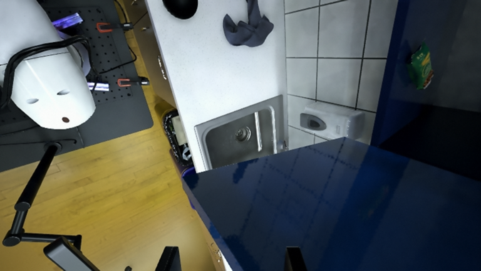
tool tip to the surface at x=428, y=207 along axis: 0.123 m.
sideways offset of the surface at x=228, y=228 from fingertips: Left 0.007 m.
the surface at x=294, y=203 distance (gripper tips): 0.147 m.
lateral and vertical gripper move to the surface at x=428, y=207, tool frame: Right 0.247 m and down 0.066 m.
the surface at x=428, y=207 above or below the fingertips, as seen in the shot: Above.
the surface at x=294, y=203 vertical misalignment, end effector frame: Down 0.055 m.
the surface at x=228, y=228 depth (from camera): 0.198 m.
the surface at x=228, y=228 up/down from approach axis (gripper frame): Down 0.051 m.
